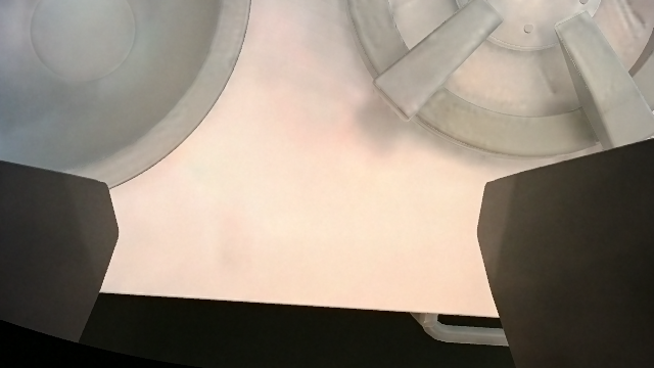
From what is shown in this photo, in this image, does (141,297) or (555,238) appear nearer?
(555,238)

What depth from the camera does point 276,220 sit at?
250 millimetres

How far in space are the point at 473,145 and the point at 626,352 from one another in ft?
0.60

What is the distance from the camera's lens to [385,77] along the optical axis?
22.9cm

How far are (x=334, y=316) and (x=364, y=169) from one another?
0.51 m

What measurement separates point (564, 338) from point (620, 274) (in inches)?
0.68

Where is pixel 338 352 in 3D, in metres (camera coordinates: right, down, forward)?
(0.013, 0.179, 0.740)

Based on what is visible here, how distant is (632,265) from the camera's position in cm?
6.4

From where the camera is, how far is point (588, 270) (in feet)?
0.24

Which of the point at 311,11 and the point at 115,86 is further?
the point at 115,86

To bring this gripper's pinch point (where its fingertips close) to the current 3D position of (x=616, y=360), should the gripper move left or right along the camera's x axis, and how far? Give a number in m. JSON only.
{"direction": "right", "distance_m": 0.033}

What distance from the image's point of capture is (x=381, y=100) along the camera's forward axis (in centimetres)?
25.3

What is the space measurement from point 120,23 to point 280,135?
110 mm

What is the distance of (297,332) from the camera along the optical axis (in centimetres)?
74.0

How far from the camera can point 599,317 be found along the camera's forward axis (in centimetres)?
7.1

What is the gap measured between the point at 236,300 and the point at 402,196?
0.231 feet

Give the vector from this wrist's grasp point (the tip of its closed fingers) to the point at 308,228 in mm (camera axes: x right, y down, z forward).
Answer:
(-2, 12, 132)

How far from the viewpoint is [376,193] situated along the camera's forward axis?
9.89 inches

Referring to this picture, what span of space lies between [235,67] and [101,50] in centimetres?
9.0

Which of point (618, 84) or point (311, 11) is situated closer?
point (618, 84)

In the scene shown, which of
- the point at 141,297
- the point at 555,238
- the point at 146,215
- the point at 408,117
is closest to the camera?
the point at 555,238

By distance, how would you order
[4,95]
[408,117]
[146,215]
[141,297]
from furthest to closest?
[141,297], [4,95], [146,215], [408,117]

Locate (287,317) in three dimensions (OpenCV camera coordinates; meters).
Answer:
(-0.042, 0.142, 0.741)

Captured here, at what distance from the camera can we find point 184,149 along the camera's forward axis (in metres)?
0.25

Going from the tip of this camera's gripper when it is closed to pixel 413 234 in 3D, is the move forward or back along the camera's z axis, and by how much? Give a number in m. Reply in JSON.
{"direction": "forward", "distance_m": 0.133}

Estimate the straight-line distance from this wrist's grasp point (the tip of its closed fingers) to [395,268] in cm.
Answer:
13.8

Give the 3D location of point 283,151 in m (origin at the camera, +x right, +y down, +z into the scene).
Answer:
(-0.016, -0.012, 0.251)
